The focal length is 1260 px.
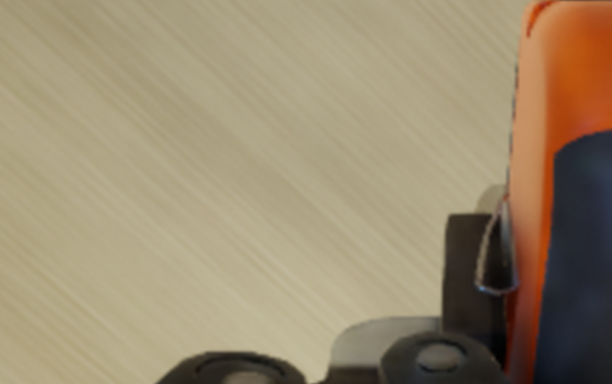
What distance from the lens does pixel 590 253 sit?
12.4 centimetres

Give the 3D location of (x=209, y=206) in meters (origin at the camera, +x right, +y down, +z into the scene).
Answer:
(-0.022, 0.003, 0.301)

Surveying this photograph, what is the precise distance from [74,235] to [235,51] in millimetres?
60

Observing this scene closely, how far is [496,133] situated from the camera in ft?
0.946

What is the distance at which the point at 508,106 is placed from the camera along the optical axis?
286 millimetres

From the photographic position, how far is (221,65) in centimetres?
28.9

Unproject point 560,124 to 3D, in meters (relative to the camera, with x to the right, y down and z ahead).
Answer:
(0.027, -0.007, 0.131)

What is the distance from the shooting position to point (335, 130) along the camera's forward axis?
29.2 cm

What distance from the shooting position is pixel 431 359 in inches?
4.81

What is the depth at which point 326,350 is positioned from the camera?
0.311 metres

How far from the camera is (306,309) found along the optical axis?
1.011 feet

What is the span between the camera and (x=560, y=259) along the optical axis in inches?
4.96

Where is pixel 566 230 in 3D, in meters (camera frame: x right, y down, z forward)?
(0.026, 0.004, 0.126)
